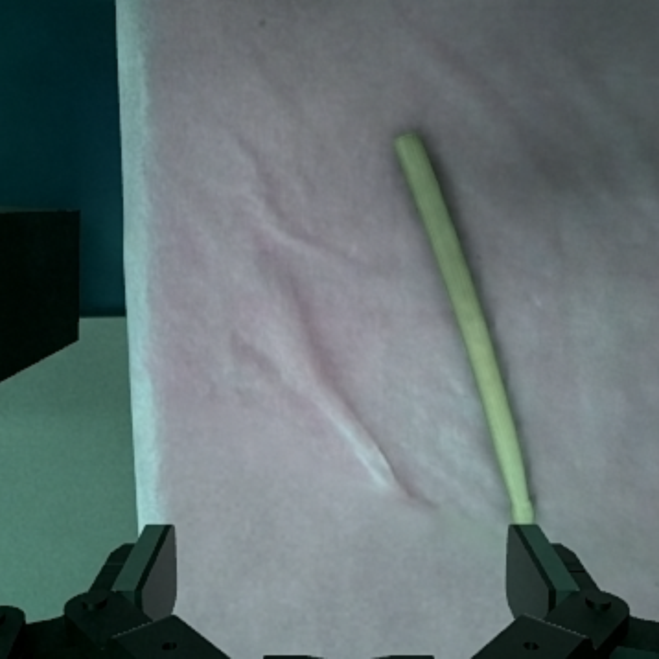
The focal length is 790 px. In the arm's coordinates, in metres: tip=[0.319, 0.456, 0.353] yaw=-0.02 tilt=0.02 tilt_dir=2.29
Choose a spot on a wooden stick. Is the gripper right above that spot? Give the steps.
Wooden stick: at (510, 475)
Spot straight below the gripper: (337, 358)
Offset right in the image ≈ 0.101 m
Offset up in the image ≈ -0.067 m
Image right, in the arm's axes = (cos(yaw), sin(yaw)) = (cos(-0.02), sin(-0.02)) = (1.000, -0.020)
Image up, in the arm's axes = (-sin(yaw), cos(yaw)) = (0.020, 1.000)
Move = offset right × image right + offset up × image up = 0.101 × (1.000, -0.020) + (-0.067) × (0.020, 1.000) = (0.100, -0.069) m
Target = tip + move = (0.319, 0.456) + (0.100, -0.069) = (0.419, 0.387) m
Length of the move = √(0.100² + (-0.069)²) = 0.121 m
Lined up (within 0.02 m)? 0.121 ≥ 0.02, so no
